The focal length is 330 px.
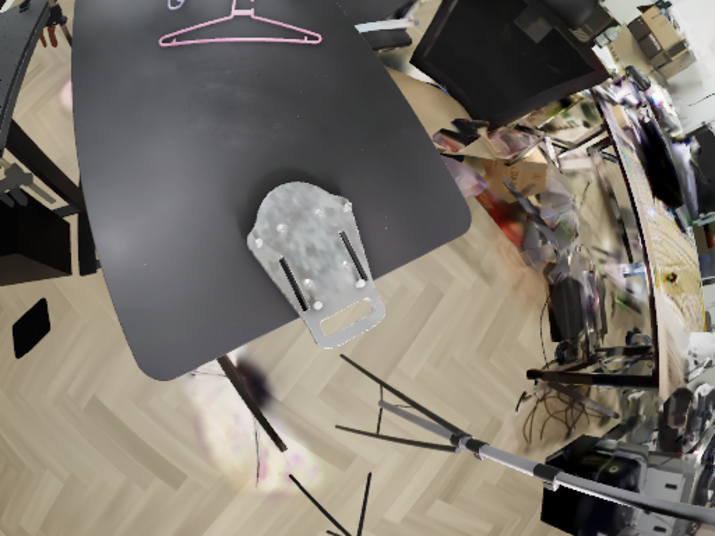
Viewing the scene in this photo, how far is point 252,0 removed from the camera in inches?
24.61

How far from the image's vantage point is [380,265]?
0.593m

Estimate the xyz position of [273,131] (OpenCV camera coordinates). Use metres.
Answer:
(-0.159, -0.257, 0.581)

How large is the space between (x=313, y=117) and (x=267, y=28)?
29.6cm

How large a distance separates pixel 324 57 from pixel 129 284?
61.8cm

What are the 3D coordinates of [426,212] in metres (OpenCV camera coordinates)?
(0.137, -0.109, 0.645)

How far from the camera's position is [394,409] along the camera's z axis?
3.056ft

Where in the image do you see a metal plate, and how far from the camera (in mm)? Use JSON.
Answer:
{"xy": [314, 244], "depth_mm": 543}

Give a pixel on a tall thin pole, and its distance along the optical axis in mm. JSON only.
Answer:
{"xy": [574, 482], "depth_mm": 330}

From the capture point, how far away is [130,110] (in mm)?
500

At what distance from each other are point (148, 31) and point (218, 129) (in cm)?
37.8

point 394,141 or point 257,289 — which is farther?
point 394,141

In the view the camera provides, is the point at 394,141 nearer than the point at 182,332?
No

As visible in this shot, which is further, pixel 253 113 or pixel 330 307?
pixel 253 113

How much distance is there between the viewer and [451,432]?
0.629 m

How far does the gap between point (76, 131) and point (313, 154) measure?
0.500m

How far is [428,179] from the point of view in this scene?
0.663 meters

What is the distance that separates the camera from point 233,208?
0.533 metres

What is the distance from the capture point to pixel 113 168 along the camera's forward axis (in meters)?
0.475
